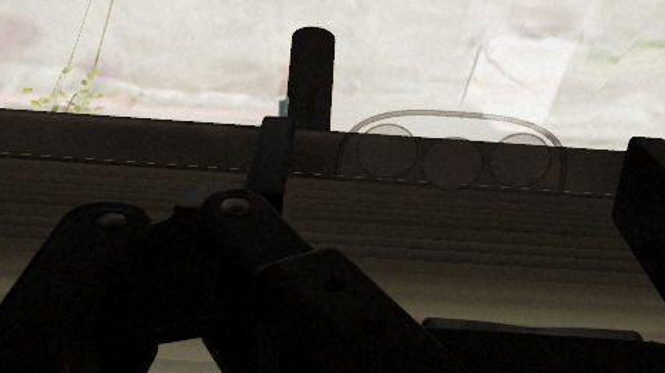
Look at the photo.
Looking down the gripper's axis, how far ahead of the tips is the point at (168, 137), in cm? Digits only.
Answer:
0.6
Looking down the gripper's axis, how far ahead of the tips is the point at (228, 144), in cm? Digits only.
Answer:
0.6
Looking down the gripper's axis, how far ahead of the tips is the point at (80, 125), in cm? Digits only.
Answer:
0.7
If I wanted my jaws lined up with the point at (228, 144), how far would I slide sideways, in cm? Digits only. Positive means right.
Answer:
-5.3
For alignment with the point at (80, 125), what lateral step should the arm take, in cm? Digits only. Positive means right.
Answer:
-9.0
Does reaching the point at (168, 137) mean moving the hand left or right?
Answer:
left
